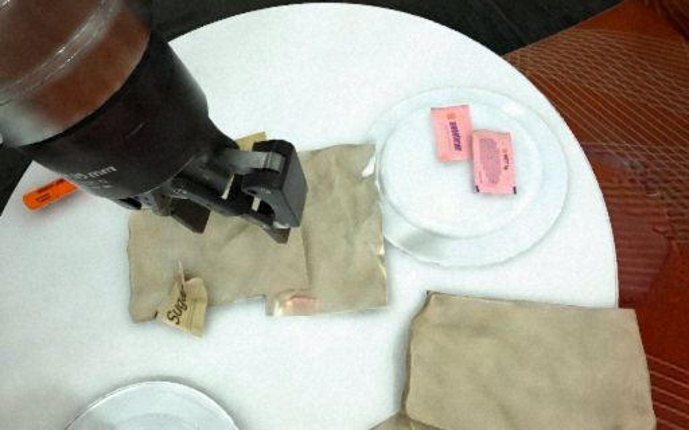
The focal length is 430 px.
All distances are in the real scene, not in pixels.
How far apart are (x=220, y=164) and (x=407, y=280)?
20.9 centimetres

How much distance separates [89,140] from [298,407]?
26.0 cm

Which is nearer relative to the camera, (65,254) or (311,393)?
(311,393)

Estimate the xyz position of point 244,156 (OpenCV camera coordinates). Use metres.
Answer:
(-0.050, -0.029, 0.215)

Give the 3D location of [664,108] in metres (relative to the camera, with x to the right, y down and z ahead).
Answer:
(0.516, -0.173, 0.692)

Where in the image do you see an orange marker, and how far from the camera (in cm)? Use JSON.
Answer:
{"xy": [49, 190], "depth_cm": 44.5}

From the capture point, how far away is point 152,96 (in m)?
0.165

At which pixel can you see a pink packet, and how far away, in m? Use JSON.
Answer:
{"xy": [487, 144], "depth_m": 0.380}

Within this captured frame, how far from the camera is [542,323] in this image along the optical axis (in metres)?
0.329

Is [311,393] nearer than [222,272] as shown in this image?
Yes

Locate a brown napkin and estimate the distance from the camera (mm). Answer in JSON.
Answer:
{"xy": [357, 215], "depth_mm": 390}

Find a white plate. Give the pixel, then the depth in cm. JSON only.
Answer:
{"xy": [443, 211], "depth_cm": 36.9}

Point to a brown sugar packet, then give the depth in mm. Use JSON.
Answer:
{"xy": [187, 301], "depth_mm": 376}

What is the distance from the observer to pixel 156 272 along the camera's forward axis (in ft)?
1.303

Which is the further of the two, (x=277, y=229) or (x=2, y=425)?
(x=2, y=425)

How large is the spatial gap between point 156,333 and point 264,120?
0.779 ft

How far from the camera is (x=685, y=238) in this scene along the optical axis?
1.960 ft

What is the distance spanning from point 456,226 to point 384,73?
0.199 metres

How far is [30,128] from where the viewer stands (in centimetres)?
13.6

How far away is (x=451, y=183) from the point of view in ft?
1.243

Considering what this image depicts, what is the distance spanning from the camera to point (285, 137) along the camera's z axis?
448 millimetres

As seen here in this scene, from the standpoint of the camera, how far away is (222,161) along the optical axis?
0.695ft
